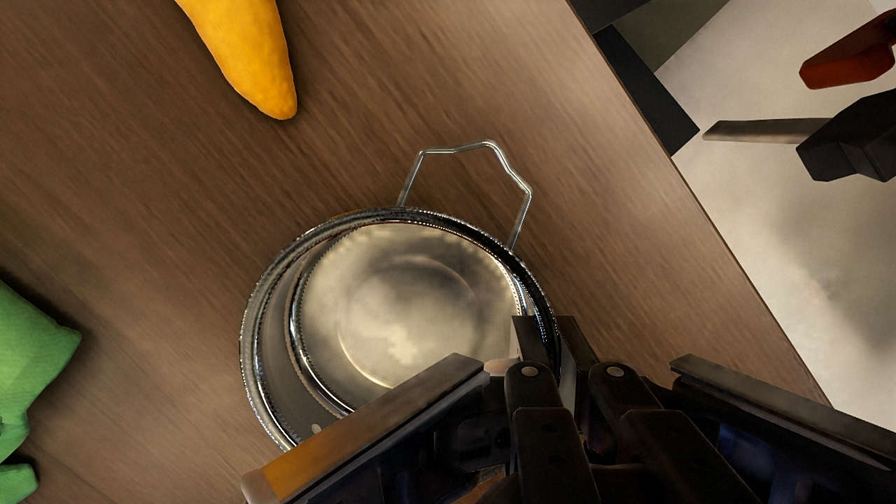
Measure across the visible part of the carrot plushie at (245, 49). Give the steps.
Actual span ≈ 2.5 cm
Opposite edges: (219, 67), (282, 27)
Apparent span = √((282 − 219)² + (67 − 27)²) = 75 px
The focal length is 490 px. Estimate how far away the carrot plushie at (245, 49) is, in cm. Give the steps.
Depth = focal length × actual span / apparent span = 490 × 2.5 / 75 = 16.3 cm
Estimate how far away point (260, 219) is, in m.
0.20
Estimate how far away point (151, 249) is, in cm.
20.0
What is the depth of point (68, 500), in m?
0.23
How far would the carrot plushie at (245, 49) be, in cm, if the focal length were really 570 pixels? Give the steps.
Depth = focal length × actual span / apparent span = 570 × 2.5 / 75 = 19.0 cm
